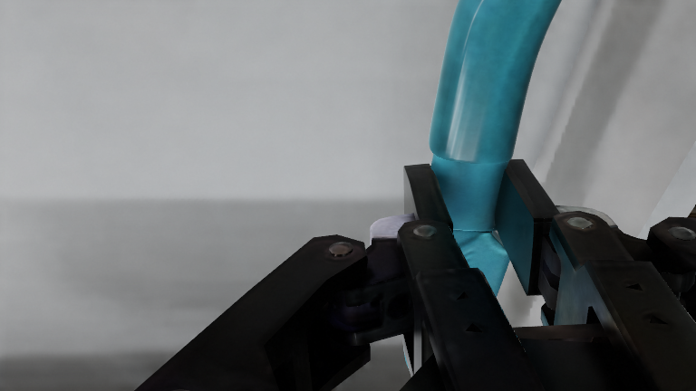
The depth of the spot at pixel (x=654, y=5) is 17 cm.
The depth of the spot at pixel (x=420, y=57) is 21 cm.
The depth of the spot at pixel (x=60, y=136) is 23 cm.
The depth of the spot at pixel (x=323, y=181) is 25 cm.
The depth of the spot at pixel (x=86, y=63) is 21 cm.
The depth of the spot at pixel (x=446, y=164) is 16 cm.
